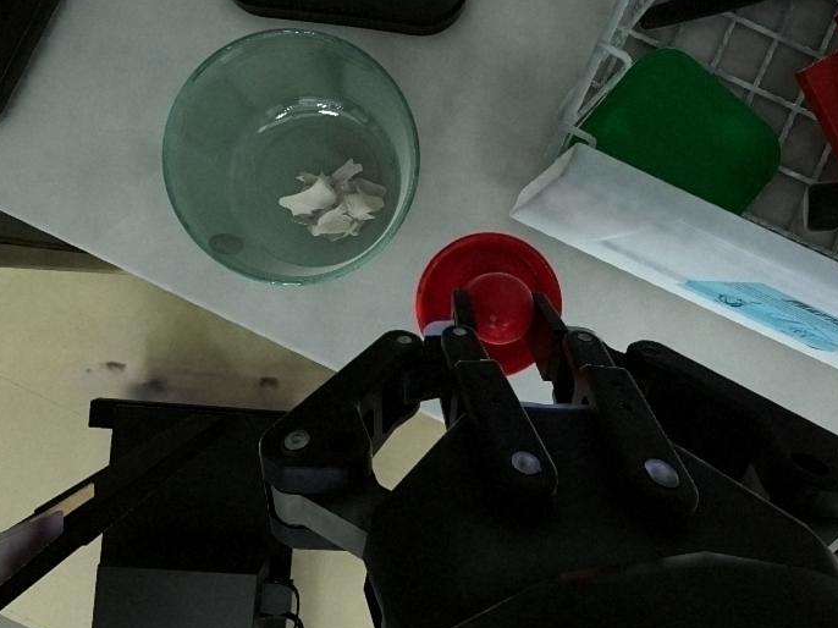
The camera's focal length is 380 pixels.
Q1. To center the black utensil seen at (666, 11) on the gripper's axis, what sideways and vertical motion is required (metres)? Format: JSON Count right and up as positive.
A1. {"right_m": 0.141, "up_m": 0.154}

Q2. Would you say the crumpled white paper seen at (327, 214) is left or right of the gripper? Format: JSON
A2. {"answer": "left"}

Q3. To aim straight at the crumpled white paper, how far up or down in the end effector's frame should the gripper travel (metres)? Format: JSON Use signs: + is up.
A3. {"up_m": 0.028}

